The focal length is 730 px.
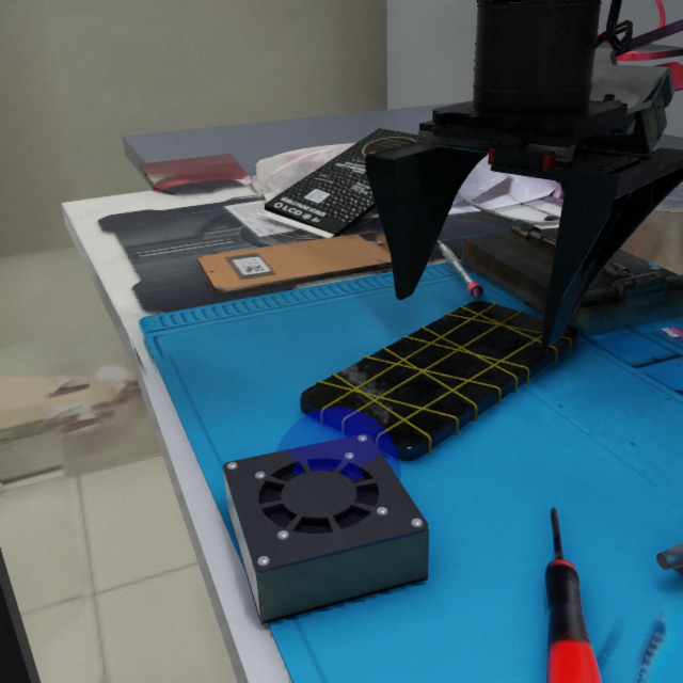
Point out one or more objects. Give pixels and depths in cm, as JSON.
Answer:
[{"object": "small silver screwdriver", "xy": [474, 290], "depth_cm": 49.0}, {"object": "tan phone screen panel", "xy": [303, 264], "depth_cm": 55.4}, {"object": "red rectangular sheet", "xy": [186, 177], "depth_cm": 83.8}, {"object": "dark grey cooling fan", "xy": [339, 461], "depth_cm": 28.2}]

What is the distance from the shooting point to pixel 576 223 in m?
0.32

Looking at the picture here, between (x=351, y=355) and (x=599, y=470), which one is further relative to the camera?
(x=351, y=355)

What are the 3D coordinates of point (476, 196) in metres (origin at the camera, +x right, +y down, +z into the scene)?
(0.126, -0.135, 0.680)

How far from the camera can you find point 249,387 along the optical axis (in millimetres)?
392

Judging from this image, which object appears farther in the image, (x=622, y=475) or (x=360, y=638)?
(x=622, y=475)

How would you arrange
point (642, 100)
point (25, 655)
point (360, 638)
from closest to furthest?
point (360, 638) → point (642, 100) → point (25, 655)

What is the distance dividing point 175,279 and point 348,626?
0.36m

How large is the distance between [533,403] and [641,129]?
0.558 feet

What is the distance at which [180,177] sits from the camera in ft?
2.75

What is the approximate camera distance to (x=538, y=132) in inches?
13.08

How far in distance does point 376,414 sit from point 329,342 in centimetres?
10.2

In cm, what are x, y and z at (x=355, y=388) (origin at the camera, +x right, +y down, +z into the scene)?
(0.7, 2.4, 36.7)

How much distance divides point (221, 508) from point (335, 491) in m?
0.06

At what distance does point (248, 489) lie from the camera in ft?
0.89

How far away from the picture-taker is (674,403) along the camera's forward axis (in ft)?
1.19

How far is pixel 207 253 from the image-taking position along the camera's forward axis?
59.6 cm

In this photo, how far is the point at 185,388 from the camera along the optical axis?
0.39m
